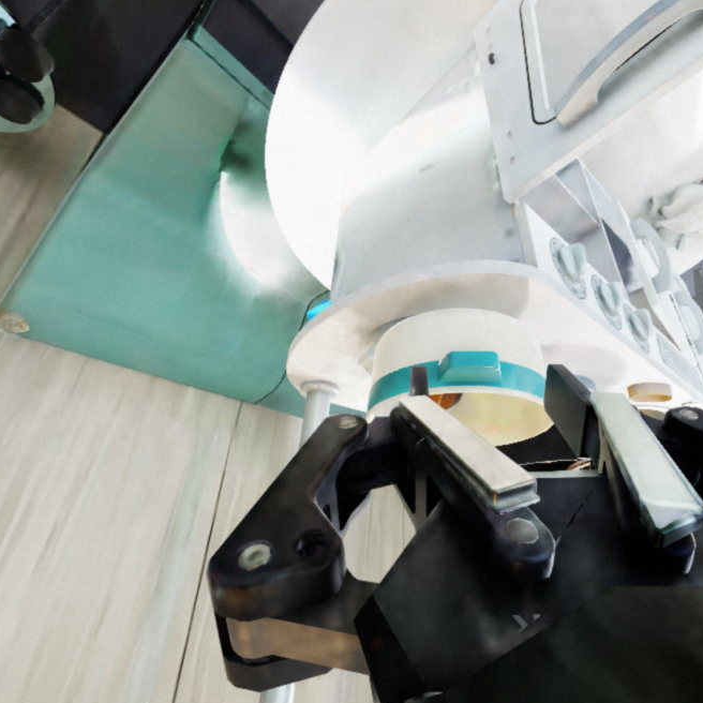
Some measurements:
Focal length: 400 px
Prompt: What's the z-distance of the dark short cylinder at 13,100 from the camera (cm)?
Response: around 107.8 centimetres

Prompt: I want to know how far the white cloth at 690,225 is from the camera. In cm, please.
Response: around 63.2 centimetres

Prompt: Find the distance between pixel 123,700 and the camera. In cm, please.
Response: around 121.3 centimetres

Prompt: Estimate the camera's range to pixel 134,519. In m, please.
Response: around 1.329 metres

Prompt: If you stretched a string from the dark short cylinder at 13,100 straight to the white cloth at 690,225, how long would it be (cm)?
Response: around 153.8 centimetres

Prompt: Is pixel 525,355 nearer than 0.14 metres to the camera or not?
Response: no

